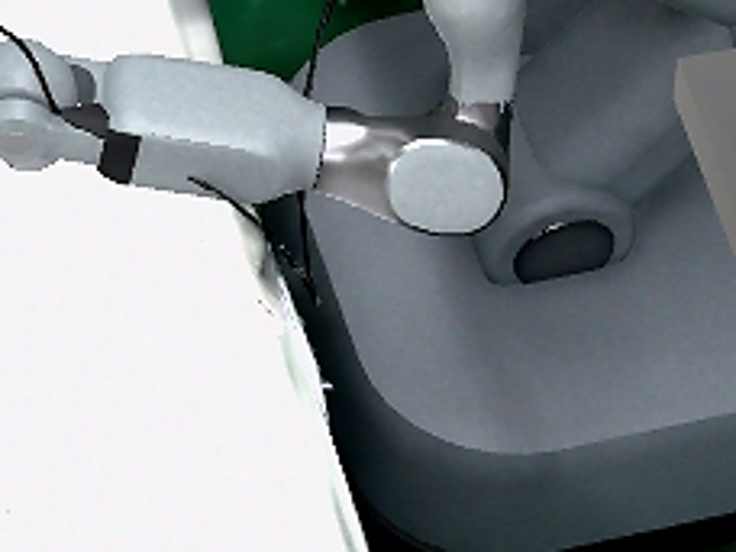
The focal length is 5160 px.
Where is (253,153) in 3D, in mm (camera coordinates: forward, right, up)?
(4163, -92, 99)

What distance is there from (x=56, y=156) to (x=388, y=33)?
0.96 meters

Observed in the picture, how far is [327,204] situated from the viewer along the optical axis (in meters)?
4.95

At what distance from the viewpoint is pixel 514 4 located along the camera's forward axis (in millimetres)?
4170

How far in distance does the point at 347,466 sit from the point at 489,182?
823 mm

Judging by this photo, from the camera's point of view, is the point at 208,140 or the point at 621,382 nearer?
the point at 208,140

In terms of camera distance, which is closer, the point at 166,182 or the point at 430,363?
the point at 166,182

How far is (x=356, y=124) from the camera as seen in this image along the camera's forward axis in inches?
165.15

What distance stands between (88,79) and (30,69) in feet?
0.23

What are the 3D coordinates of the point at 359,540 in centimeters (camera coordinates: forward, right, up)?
(418.2, -0.7, -21.4)

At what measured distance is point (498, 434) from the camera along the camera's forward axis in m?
4.79

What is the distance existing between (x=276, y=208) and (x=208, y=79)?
850 millimetres

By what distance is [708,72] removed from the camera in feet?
8.68

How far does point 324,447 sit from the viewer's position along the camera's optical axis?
4.24 metres

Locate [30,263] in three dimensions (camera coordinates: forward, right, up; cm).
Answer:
(435.2, -28.4, 1.1)

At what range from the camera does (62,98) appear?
163.70 inches

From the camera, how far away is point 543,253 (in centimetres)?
484.7

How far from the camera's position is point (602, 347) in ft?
15.85

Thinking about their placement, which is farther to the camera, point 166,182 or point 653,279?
point 653,279

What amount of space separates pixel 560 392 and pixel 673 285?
166mm

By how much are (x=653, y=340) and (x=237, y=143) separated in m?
0.79
